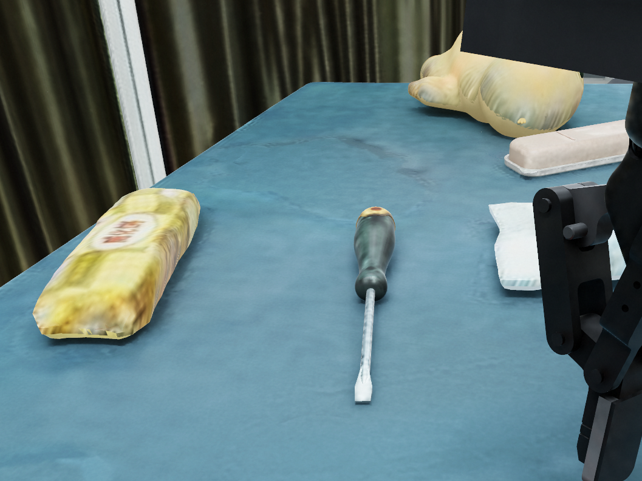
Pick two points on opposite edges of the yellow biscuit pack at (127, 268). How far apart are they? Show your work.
Actual span ≈ 6.7 cm
Endpoints: (79, 244), (165, 288)
Apparent span = √((165 − 79)² + (288 − 244)²) = 97 px
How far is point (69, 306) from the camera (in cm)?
45.4
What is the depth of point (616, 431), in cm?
25.9
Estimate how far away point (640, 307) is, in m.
0.231
